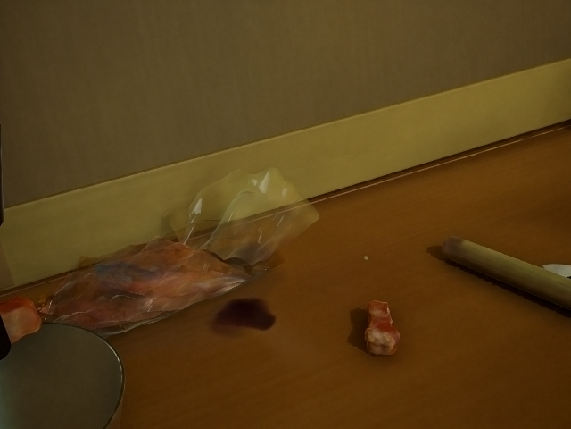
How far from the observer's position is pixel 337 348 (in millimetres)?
272

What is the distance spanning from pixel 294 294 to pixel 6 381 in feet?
0.412

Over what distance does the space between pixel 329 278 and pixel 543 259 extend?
0.098 metres

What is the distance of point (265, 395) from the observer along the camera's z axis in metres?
0.251

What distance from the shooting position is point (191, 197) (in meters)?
0.361

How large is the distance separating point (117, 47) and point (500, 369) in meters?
0.219

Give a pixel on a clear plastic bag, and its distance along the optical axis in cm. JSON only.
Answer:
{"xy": [132, 279], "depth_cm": 30.7}

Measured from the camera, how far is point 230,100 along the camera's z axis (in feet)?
1.167

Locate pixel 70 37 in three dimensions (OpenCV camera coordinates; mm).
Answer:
(-98, -81, 314)

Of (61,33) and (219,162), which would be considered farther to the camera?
(219,162)

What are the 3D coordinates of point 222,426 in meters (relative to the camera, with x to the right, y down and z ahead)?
(-0.022, 0.073, 0.239)

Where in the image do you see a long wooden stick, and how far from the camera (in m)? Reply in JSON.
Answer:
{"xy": [533, 279], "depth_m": 0.284}

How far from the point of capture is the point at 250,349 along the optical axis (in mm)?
276

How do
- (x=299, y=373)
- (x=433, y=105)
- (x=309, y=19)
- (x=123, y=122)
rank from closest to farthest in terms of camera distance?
(x=299, y=373) < (x=123, y=122) < (x=309, y=19) < (x=433, y=105)

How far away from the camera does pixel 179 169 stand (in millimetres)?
353

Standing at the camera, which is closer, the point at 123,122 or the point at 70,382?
the point at 70,382

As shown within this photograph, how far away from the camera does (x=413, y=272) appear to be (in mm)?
316

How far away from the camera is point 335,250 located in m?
0.341

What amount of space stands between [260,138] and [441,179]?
11.2cm
